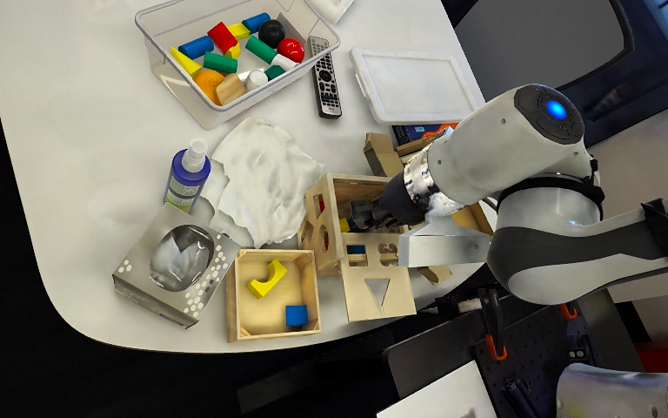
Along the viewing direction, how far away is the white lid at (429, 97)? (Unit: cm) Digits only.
96.4
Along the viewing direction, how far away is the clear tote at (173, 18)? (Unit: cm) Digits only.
67.0
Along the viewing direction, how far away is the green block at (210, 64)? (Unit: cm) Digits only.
74.3
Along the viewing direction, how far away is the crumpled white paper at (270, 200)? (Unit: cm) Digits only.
70.8
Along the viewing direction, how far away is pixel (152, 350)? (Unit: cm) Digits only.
56.4
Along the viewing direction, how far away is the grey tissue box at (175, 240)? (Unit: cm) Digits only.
50.2
